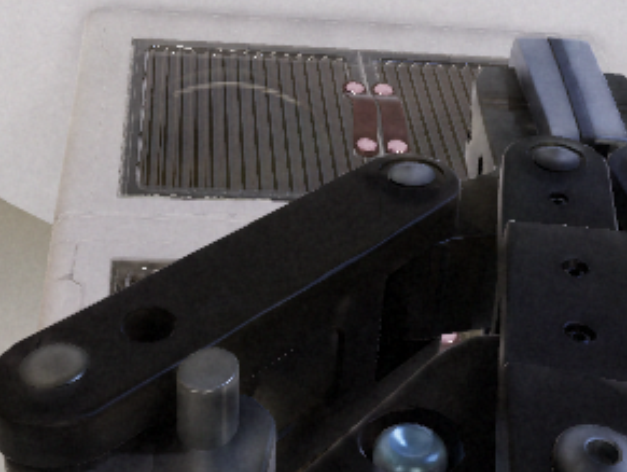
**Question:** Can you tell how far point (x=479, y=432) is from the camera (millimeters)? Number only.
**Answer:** 87

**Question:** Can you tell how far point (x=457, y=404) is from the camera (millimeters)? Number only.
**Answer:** 89

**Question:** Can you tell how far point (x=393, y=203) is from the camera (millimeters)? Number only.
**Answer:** 113

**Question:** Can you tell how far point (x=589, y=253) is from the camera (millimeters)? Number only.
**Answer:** 98

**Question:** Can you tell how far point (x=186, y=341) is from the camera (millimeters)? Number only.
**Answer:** 93

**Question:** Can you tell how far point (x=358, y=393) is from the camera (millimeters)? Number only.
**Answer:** 117

